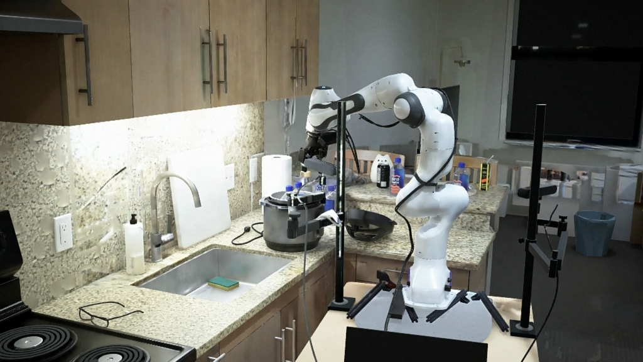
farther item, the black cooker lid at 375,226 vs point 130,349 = The black cooker lid at 375,226.
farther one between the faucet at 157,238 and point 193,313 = The faucet at 157,238.
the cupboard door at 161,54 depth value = 6 ft.
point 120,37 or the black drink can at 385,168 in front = Point 120,37.
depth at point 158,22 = 6 ft.
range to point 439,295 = 7 ft.
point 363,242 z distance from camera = 9 ft.
